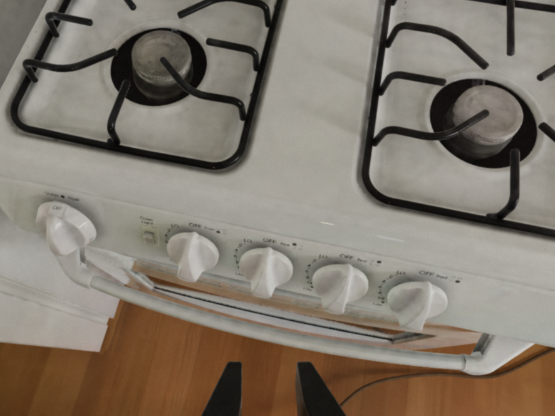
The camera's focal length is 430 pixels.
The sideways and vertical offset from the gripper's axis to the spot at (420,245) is 0.140 metres right and 0.101 metres down.
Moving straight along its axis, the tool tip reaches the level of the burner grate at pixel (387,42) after 0.361 metres.
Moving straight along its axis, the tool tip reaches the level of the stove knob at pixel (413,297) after 0.208 metres.
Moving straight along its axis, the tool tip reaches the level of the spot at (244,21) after 0.422 metres.
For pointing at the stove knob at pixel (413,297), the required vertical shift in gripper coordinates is down.
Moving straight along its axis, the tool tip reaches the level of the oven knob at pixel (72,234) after 0.266 metres.
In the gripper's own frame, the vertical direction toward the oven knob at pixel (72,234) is down.
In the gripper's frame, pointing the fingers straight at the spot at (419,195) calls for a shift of 0.152 metres right and 0.079 metres down.
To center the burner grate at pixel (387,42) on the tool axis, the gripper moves 0.135 metres right and 0.040 metres up.
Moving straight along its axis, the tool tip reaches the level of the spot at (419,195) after 0.262 metres.
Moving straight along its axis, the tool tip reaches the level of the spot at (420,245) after 0.212 metres.
